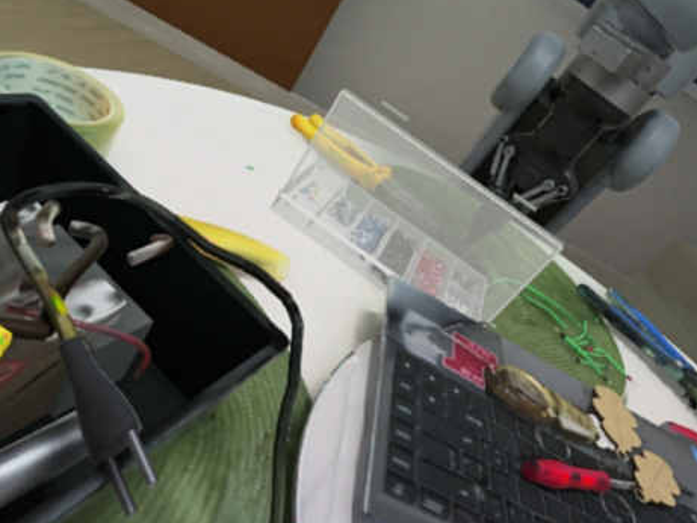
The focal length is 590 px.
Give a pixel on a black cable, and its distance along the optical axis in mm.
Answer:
[99,427], 185 mm

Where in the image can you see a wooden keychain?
(610,404)

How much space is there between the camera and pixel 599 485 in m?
0.398

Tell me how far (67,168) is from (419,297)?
270 millimetres

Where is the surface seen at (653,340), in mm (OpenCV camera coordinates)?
(388, 100, 773)

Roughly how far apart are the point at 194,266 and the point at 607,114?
415 mm

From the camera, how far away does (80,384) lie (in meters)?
0.192

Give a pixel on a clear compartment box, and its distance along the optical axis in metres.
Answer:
[351, 173], 0.481 metres

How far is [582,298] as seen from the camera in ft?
2.603

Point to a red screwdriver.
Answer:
(573, 476)

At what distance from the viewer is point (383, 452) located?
33.1cm

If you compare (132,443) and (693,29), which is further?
(693,29)

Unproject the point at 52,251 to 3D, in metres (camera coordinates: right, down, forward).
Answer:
(-0.147, -0.005, 0.288)

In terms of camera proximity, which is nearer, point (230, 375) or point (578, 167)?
point (230, 375)

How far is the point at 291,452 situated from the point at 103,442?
179 mm

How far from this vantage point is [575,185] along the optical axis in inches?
23.10

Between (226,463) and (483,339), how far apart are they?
236 mm

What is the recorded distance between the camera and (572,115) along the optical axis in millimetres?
555

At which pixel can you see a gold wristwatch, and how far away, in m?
[520,387], 0.418 m

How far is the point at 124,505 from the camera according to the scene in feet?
0.622

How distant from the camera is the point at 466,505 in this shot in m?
0.336

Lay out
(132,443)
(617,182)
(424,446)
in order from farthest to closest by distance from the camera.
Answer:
(617,182) → (424,446) → (132,443)
